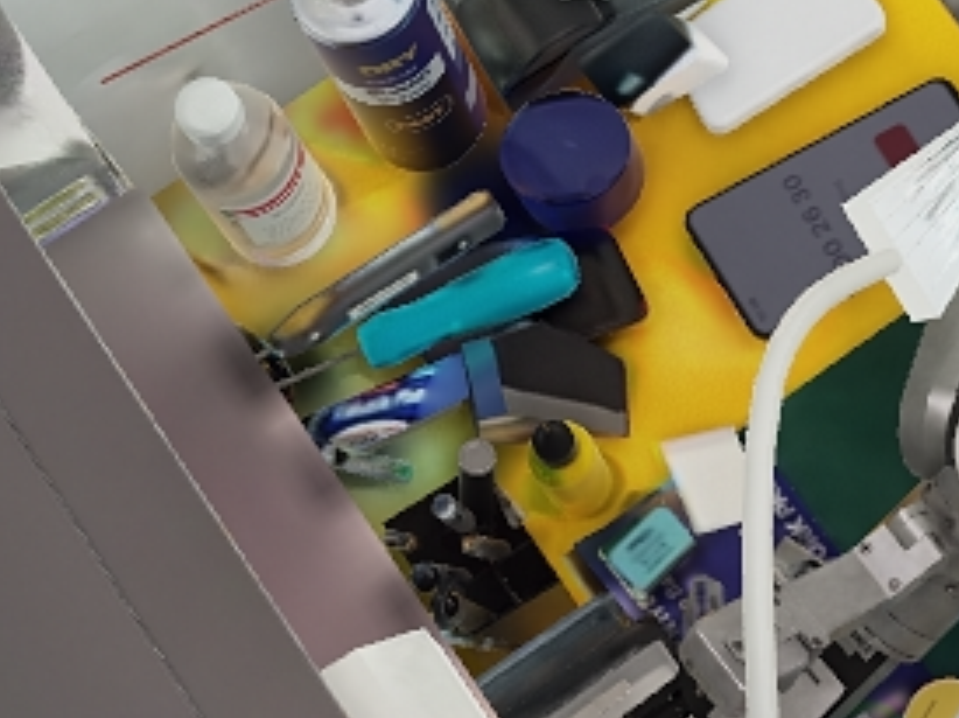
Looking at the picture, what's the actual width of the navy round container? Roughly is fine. Best guess: 7 cm.
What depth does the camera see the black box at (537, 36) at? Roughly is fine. 210 cm from the camera.
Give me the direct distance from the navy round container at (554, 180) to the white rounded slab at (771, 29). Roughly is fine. About 15 cm apart.
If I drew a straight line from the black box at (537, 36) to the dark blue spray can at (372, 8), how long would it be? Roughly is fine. I get 16 cm.
